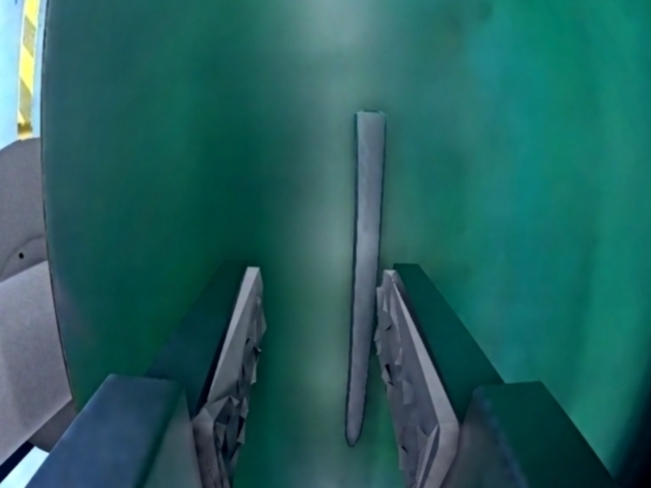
<question>Do we move right or left to line up with the spot at (x=370, y=324)?
[A] left
[B] right</question>
<answer>[B] right</answer>
<question>Do we move right or left to line up with the spot at (x=548, y=348)?
[A] right
[B] left</question>
<answer>[A] right</answer>
<question>I need the offset from my fingertips to the grey metal stick located at (x=364, y=129) along my own left/right, up/down and forward/back axes.
[A] 0.9 cm to the right, then 2.9 cm down, then 2.4 cm forward
[B] 0.9 cm to the right, then 2.9 cm up, then 2.4 cm forward</question>
<answer>[B] 0.9 cm to the right, then 2.9 cm up, then 2.4 cm forward</answer>
<question>How far ahead of the fingertips is the spot at (x=370, y=324), measured along the gripper's pointing direction?</question>
<answer>1.6 cm</answer>
<question>wrist camera vertical offset from the gripper axis to the spot at (x=370, y=324)</question>
<answer>1.3 cm down</answer>
